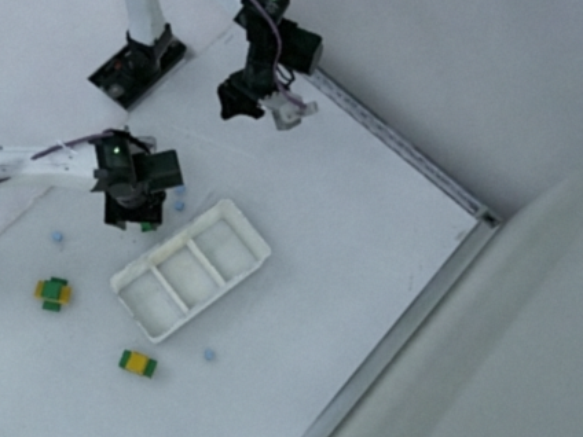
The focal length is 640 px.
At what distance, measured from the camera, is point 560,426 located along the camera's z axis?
1.696ft

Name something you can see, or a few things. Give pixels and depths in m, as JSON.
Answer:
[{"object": "white container", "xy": [165, 300], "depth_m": 1.230}]

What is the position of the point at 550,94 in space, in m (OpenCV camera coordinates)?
(0.444, -0.213, 1.151)

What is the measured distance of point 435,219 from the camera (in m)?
1.39

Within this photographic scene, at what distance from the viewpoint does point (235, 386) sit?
1.20 metres

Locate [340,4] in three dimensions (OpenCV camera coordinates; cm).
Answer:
(9.5, -42.7, 130.7)

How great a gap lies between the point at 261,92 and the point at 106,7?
0.53m

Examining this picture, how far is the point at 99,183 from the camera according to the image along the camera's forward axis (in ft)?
3.07

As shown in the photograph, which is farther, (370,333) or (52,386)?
(370,333)

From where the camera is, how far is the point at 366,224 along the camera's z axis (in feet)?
4.46

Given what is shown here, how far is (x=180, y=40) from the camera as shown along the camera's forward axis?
1.43 m

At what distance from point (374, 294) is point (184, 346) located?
39.8 cm

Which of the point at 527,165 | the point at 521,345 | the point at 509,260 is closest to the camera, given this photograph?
the point at 521,345

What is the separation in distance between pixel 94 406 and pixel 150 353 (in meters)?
0.14

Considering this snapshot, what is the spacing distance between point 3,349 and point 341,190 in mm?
749

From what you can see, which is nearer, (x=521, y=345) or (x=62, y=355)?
(x=521, y=345)

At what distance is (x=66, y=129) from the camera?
4.313 ft

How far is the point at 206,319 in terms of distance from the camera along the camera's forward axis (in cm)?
123.6
